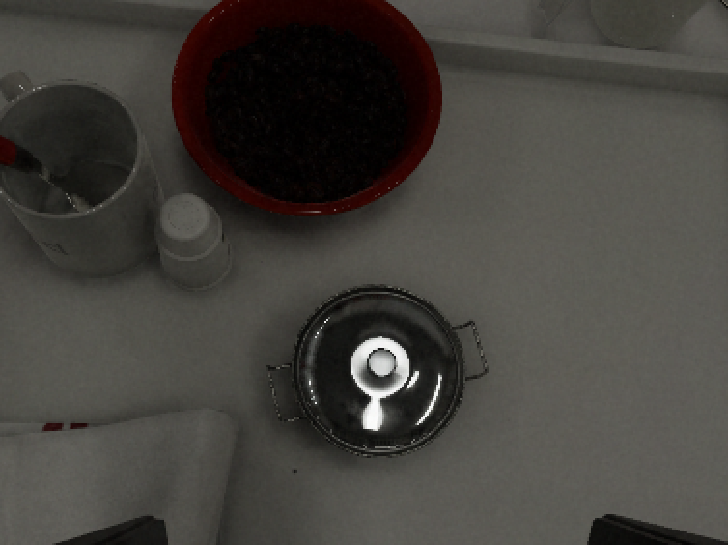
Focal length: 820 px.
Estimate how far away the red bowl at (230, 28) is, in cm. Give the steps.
True size ≈ 16.2 cm
Edge pixels: (171, 96), (441, 96)
Apparent size = 441 − 171 = 270 px
Depth = focal length × true size / apparent size = 820 × 16.2 / 270 = 49.2 cm
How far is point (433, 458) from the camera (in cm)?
48.6
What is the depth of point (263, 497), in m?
0.474
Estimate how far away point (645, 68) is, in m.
0.552
